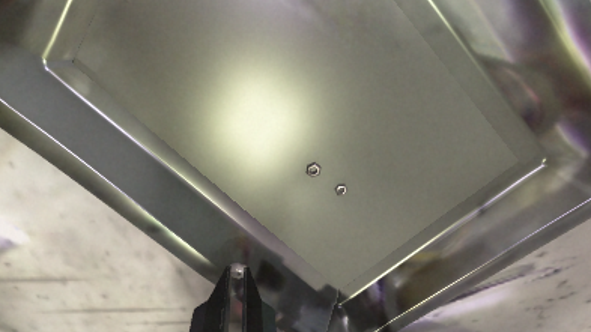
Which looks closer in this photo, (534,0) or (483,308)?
(534,0)

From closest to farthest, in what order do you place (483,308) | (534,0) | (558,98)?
1. (534,0)
2. (558,98)
3. (483,308)

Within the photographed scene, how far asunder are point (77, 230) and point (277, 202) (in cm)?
14.1

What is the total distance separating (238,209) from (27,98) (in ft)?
0.416

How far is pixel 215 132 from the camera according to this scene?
163mm

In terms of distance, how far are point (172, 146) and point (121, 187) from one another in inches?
1.44

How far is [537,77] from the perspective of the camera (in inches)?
6.59

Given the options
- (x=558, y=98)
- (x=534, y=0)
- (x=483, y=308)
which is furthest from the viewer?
(x=483, y=308)

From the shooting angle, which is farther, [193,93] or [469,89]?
[469,89]

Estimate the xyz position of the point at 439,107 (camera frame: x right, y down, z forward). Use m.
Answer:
(0.074, -0.029, 0.179)

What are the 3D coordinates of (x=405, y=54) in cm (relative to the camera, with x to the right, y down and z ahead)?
(5.1, -5.3, 16.6)

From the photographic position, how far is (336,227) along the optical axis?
0.658 feet

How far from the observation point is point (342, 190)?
0.623ft

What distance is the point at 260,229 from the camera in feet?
0.633

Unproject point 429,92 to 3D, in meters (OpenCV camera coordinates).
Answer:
(0.067, -0.036, 0.175)

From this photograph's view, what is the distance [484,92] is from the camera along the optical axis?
0.594ft

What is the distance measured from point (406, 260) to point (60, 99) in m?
0.241

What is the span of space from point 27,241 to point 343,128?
0.748 ft

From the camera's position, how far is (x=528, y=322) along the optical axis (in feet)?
0.888

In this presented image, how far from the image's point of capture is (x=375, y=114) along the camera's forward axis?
175 millimetres

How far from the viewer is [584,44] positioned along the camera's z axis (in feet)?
0.502

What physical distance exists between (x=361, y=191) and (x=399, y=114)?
0.049m
